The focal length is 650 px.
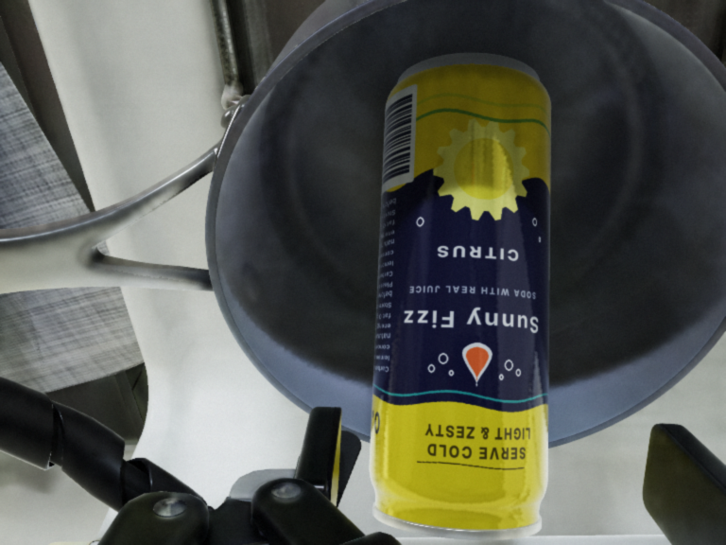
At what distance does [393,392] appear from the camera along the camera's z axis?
197 mm

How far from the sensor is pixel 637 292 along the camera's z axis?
253 millimetres

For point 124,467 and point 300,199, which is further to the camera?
point 300,199

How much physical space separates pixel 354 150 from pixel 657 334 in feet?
0.438

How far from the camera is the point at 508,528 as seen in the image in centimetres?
18.7

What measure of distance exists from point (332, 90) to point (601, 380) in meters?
0.149

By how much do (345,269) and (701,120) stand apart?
0.497 ft

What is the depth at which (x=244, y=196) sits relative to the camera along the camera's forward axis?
0.765 ft

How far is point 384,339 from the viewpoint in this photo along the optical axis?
20.5 cm

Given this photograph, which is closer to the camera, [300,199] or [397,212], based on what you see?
[397,212]

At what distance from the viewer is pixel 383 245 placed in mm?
213

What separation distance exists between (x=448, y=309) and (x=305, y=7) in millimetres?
170

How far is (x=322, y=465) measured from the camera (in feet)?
0.410

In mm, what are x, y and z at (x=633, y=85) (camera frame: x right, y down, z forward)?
(101, -70, 243)

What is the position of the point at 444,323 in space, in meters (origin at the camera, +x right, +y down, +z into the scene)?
(0.024, 0.015, 0.191)

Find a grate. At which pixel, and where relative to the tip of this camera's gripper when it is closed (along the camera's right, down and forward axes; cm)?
[220, 30], offset (-9.1, -14.4, 11.1)

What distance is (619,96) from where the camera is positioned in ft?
0.810
